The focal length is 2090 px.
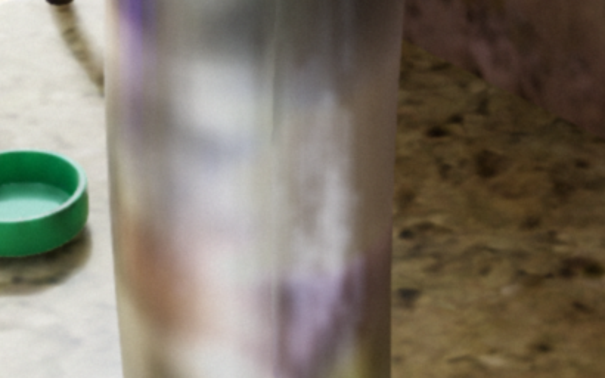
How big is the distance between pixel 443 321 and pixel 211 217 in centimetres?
15.4

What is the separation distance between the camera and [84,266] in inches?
18.50

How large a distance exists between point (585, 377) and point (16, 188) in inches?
5.73

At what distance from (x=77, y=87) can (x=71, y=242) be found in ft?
0.241

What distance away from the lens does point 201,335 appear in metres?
0.314

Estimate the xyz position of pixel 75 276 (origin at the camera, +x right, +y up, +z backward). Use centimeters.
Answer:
(-5.0, -2.0, -46.6)

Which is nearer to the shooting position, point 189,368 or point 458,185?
point 189,368

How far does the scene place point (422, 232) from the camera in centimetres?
47.8

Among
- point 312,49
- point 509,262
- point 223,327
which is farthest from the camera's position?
point 509,262

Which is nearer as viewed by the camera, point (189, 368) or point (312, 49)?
point (312, 49)

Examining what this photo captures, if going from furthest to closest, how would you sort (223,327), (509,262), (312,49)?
1. (509,262)
2. (223,327)
3. (312,49)

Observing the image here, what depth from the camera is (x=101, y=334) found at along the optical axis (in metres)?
0.447

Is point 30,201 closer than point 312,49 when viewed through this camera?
No

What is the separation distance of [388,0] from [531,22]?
224 millimetres

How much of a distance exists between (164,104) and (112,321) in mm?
162

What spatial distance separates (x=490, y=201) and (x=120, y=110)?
197 millimetres

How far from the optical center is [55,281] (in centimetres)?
46.5

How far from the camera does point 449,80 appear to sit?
53.9 cm

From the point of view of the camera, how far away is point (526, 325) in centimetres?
44.6

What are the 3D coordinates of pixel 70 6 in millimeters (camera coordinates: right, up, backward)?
(-64, 50, -581)

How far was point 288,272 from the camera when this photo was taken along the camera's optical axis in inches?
12.08

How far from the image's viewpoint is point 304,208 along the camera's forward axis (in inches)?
11.89

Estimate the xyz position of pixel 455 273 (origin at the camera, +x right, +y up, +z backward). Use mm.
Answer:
(34, -19, -463)
